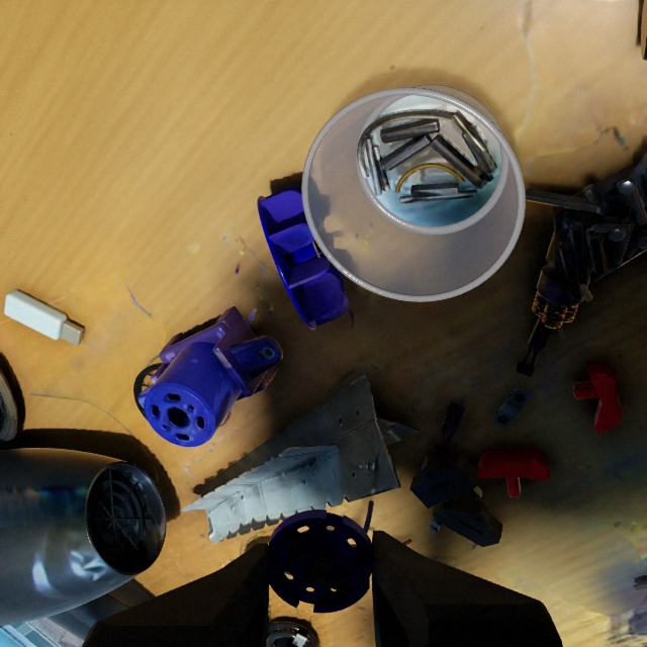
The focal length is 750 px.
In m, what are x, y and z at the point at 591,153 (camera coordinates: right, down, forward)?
(0.082, -0.052, 0.227)

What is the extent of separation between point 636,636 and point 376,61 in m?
0.26

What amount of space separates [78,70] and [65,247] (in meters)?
0.07

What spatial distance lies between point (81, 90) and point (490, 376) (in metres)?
0.18

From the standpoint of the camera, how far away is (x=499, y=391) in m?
0.28

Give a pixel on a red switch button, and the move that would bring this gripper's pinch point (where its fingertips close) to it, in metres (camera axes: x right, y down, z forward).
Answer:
(607, 380), offset (0.098, -0.040, 0.066)

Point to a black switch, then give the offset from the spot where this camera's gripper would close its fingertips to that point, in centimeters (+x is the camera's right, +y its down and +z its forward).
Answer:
(476, 529), offset (6.4, 2.5, 11.9)

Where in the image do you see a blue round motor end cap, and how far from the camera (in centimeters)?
(342, 563), 18.4 centimeters

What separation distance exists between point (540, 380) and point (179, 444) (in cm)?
13.6

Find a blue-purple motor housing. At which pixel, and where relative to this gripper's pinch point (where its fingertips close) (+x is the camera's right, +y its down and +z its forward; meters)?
(203, 369), offset (-0.044, -0.043, 0.087)

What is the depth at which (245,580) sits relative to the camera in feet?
0.47

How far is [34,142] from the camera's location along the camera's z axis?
0.937 ft

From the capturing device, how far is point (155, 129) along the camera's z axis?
26.8cm

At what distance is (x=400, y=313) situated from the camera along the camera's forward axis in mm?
276

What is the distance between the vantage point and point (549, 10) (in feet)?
0.69

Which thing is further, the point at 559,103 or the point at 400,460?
the point at 400,460

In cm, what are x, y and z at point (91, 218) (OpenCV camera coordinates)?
(-9.2, -4.2, 29.6)

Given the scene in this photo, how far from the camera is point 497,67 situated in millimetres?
222

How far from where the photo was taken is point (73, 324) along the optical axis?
0.32 m

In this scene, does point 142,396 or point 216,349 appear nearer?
point 216,349

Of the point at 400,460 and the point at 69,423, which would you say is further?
the point at 69,423
